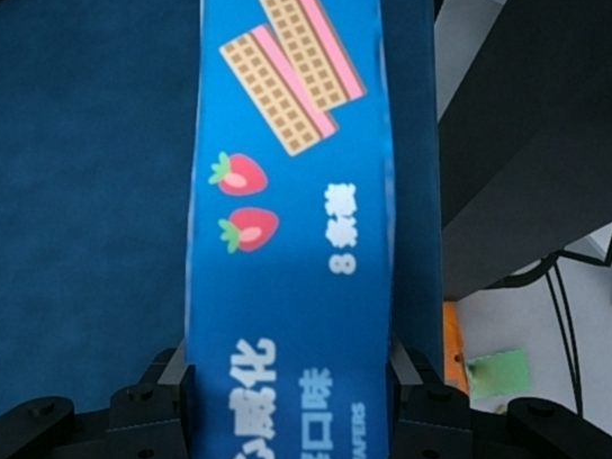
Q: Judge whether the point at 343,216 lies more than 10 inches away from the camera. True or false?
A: False.
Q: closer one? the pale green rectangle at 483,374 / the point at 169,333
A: The point at 169,333 is the nearer one.
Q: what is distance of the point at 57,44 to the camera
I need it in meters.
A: I'd estimate 0.258 meters.
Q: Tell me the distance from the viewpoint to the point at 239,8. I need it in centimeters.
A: 15.1 centimeters.
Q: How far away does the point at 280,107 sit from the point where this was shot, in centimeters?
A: Estimated at 14.4 centimeters.
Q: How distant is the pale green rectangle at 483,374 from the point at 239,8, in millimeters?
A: ~860 millimeters
